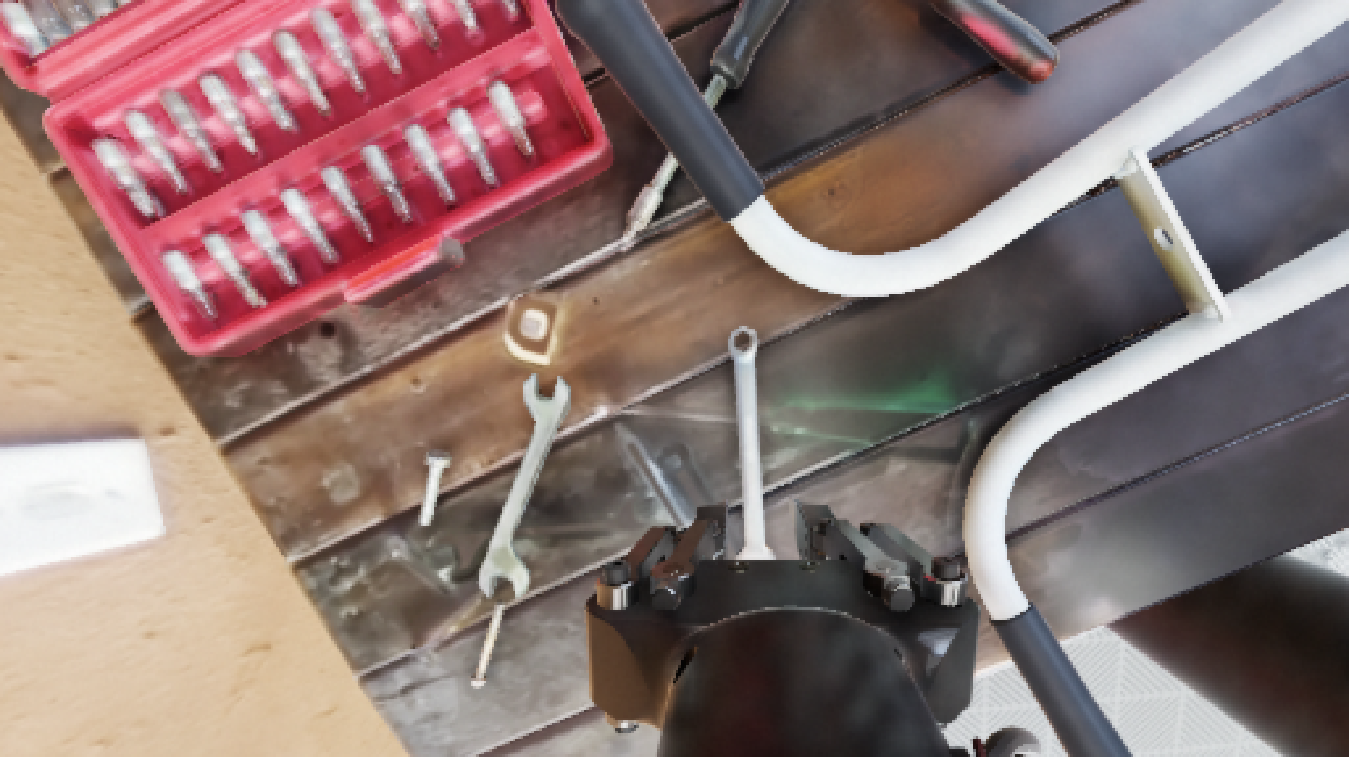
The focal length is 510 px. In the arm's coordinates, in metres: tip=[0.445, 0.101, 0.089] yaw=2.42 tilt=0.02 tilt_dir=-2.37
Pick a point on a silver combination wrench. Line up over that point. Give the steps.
Silver combination wrench: at (753, 495)
Where the gripper would land: (754, 478)
Offset right in the picture: about -0.001 m
Offset up in the picture: about -0.011 m
Picture right, in the arm's axes = (cos(yaw), sin(yaw)) = (cos(2.42), sin(2.42)) = (-0.751, 0.661)
Picture up, in the arm's axes = (-sin(yaw), cos(yaw)) = (-0.661, -0.751)
Move = offset right * picture right + offset up * picture up = -0.001 * (-0.751, 0.661) + (-0.011) * (-0.661, -0.751) = (0.008, 0.008) m
New position = tip + move = (0.445, 0.101) + (0.008, 0.008) = (0.453, 0.109) m
Length of the move = sqrt(0.008^2 + 0.008^2) = 0.011 m
Lined up to begin with (within 0.02 m)? 0.011 < 0.02, so yes
